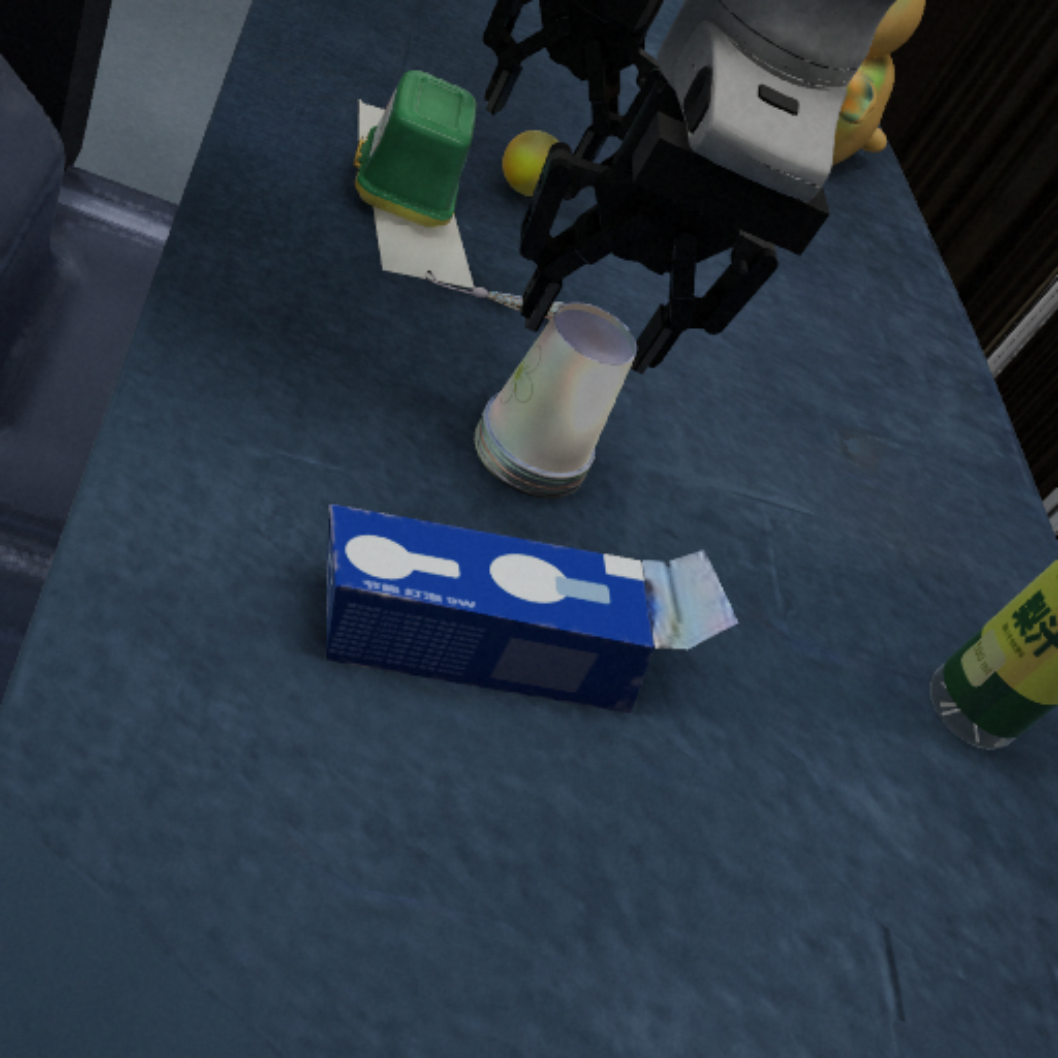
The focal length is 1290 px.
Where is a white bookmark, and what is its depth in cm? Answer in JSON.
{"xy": [401, 238], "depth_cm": 90.9}
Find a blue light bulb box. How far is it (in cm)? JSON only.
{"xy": [451, 596], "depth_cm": 63.9}
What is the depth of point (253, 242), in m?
0.839
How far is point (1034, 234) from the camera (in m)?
1.779
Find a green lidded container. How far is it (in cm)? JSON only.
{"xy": [408, 147], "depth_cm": 88.1}
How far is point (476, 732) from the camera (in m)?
0.655
